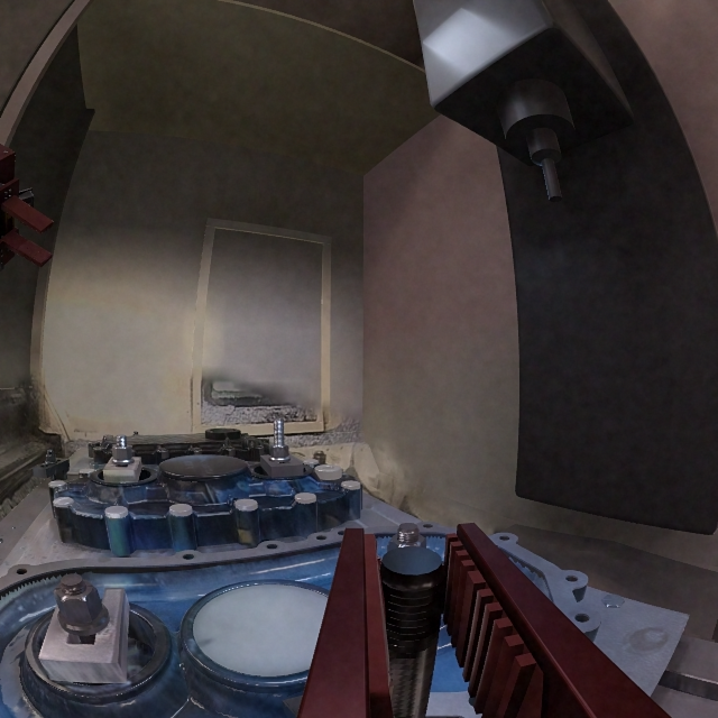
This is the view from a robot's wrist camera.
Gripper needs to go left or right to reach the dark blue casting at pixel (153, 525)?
Left.
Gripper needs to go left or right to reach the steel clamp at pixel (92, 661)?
Left.
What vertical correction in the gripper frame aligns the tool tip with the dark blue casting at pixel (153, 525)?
11.5cm down.
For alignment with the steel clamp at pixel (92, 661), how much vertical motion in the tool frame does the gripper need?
9.1cm down.
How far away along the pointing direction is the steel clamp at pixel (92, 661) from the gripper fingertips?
2.6cm.
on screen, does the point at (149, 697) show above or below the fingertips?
Below.
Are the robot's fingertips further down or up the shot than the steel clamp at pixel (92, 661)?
Up.
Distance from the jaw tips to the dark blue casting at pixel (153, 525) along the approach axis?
24.1cm.
